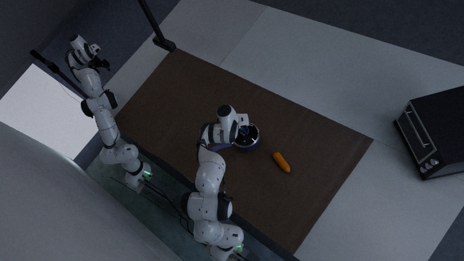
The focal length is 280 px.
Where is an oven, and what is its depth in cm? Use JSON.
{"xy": [439, 134], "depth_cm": 127.6}
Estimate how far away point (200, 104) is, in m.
2.004
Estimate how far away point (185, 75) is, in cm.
213.0
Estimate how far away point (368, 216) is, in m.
1.460
